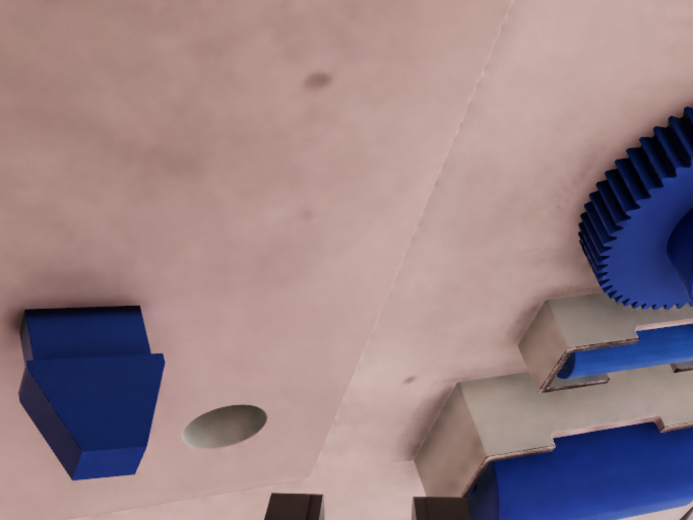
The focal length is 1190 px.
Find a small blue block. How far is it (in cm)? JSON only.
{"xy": [99, 436], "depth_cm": 17.6}
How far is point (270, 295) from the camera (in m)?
0.203
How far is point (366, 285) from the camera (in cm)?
20.9
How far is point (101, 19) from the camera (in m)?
0.143
